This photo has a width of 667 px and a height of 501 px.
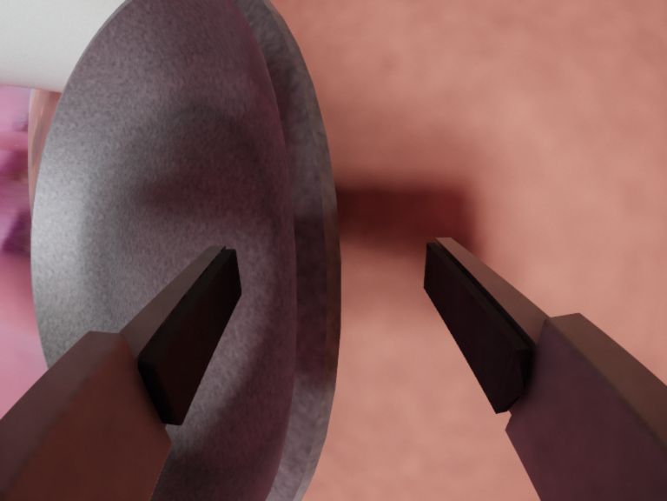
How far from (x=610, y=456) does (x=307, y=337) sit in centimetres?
5.6

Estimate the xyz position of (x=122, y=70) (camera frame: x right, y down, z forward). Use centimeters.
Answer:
(-14.6, -12.4, 17.2)

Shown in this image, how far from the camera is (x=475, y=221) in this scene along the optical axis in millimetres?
107

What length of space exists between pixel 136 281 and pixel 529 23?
0.876 ft

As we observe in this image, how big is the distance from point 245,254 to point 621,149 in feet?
0.533

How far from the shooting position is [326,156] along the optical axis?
0.219 feet

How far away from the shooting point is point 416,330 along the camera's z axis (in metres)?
0.118

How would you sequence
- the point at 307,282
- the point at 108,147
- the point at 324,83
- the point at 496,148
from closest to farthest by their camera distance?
the point at 307,282 < the point at 496,148 < the point at 324,83 < the point at 108,147

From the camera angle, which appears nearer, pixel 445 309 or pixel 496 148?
pixel 445 309

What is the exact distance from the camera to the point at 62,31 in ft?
0.661

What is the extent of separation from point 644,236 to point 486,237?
0.060 metres

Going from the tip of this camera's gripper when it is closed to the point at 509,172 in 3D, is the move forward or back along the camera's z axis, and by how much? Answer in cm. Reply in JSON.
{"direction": "forward", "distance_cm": 2.0}

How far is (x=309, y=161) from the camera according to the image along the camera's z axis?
6.5 centimetres

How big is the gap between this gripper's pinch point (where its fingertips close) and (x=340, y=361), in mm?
67

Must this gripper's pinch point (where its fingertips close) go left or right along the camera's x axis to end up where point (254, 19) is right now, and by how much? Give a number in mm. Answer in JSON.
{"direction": "left", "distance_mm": 21}

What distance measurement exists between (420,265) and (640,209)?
85 mm

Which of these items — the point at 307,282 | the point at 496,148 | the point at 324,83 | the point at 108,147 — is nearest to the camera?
the point at 307,282

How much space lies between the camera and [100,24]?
231mm

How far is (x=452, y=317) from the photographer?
0.202 feet

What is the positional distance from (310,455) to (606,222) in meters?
0.113

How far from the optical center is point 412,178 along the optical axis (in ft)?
0.387

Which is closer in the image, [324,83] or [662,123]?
[662,123]

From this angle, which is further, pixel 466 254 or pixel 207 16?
pixel 207 16

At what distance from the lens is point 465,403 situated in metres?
0.108

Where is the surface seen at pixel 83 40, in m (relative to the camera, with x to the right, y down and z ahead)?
(-0.262, -0.220, 0.228)

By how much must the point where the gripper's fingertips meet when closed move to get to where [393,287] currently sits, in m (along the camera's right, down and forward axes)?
(0.023, 0.009, 0.041)

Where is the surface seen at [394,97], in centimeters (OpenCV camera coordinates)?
(2.4, -6.0, 12.0)
